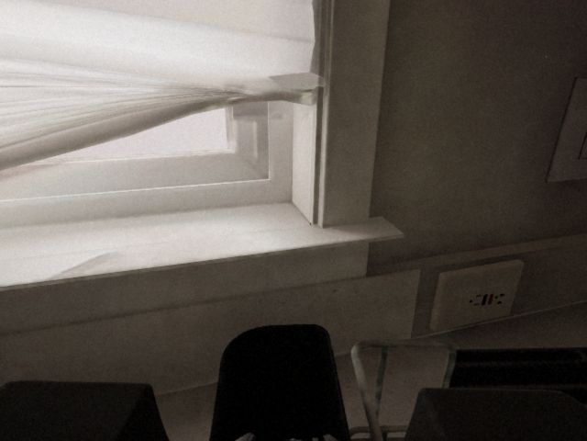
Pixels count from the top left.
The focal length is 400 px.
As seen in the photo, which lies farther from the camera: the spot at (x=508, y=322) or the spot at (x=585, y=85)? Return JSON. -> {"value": "spot at (x=508, y=322)"}
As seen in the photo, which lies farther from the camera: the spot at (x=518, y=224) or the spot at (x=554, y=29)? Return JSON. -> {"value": "spot at (x=518, y=224)"}
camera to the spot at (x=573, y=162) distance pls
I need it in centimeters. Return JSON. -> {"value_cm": 49}
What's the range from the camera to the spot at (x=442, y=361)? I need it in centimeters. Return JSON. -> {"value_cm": 47}
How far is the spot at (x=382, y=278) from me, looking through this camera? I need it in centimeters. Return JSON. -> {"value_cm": 45}
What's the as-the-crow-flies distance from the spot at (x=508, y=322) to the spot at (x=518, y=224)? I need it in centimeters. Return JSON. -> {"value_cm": 13}
